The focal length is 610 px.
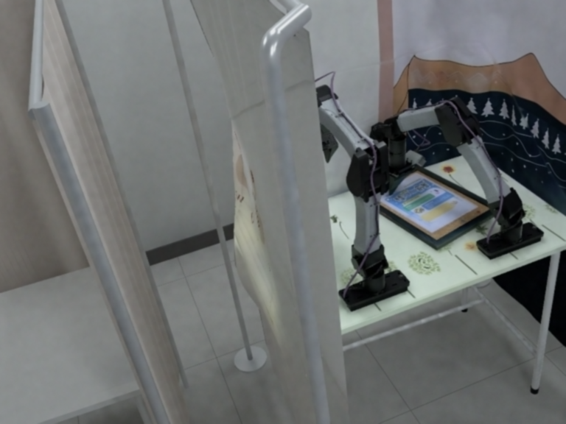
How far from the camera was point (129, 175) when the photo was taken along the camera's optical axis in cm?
294.7

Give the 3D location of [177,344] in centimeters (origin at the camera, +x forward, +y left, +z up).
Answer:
(274.0, 47.0, -59.2)

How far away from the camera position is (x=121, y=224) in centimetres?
168.1

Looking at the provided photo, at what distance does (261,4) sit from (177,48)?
3.289 ft

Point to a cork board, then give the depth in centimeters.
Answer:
(432,241), 190.9 centimeters

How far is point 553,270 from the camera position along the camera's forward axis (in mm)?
1946

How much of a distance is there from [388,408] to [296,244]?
177.6 cm

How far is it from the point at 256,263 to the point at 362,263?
0.346 meters

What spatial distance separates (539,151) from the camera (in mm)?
2018

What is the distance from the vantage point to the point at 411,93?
212.4 centimetres

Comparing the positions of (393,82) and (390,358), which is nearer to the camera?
(393,82)

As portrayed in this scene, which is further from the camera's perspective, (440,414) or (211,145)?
(211,145)

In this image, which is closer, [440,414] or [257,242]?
[257,242]

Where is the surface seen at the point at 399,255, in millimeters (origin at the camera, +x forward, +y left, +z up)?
(1899, -360, -134)

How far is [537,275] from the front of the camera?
2252 mm

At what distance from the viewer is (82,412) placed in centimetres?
157.4

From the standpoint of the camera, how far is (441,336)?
257.8 centimetres

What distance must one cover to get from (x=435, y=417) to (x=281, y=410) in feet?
1.904
